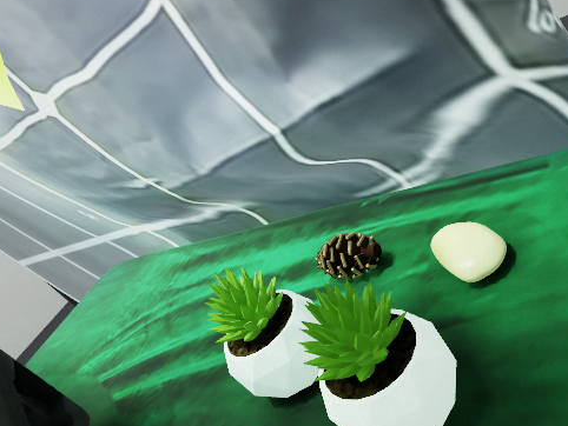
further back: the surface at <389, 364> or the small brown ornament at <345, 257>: the small brown ornament at <345, 257>
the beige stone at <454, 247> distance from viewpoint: 29.8 cm
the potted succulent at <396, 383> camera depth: 21.4 cm
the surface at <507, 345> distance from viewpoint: 24.7 cm
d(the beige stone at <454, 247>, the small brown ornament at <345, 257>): 7.7 cm
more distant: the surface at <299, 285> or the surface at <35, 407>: the surface at <299, 285>
